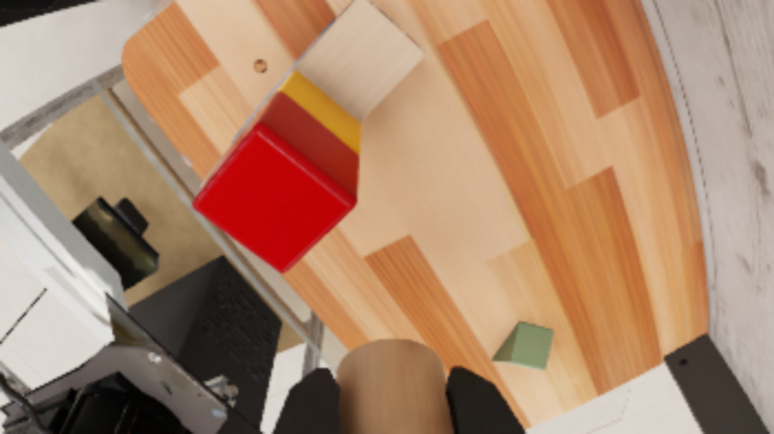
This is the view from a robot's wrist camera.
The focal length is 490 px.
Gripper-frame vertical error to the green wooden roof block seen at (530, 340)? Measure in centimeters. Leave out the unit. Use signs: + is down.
12.1
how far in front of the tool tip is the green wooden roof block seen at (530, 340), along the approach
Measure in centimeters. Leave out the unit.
14.1
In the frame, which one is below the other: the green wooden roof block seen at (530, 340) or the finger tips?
the finger tips
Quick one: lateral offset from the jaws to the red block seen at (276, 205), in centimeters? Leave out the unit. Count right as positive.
-2.7
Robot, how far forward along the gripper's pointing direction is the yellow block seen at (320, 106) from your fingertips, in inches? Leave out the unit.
2.5
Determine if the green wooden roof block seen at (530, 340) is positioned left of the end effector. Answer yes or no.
no
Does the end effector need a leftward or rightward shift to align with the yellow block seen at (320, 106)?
left
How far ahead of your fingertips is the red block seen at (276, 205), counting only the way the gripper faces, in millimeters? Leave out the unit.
22
